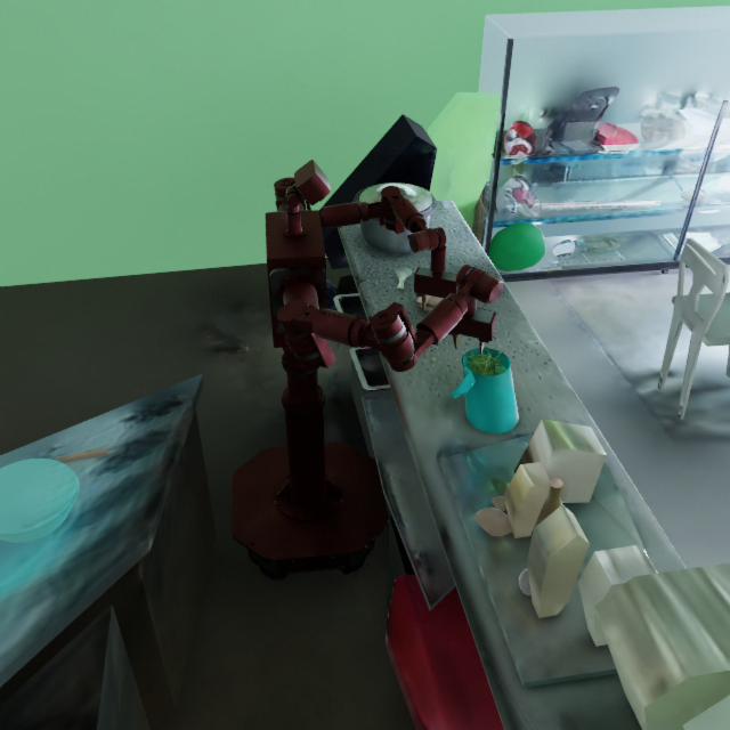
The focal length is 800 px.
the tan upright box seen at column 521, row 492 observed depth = 178 centimeters
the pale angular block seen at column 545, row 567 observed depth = 156 centimeters
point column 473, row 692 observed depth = 201 centimeters
